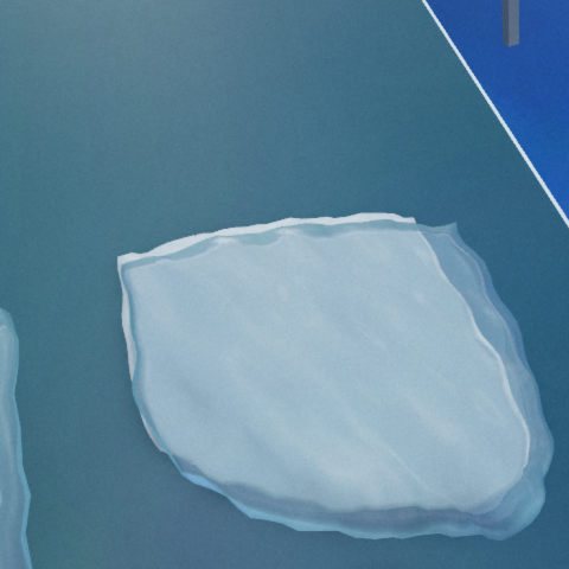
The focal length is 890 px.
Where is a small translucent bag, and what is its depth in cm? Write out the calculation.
Pixel: (338, 404)
Opposite edges: (134, 396), (530, 370)
Span in the image = √((530 − 134)² + (396 − 370)²) = 397 px
True span ≈ 16.4 cm
Distance from the camera = focal length × true span / span in the image = 890 × 16.4 / 397 = 36.8 cm
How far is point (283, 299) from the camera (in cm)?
39.3
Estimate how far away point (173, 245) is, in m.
0.436
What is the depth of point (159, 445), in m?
0.355
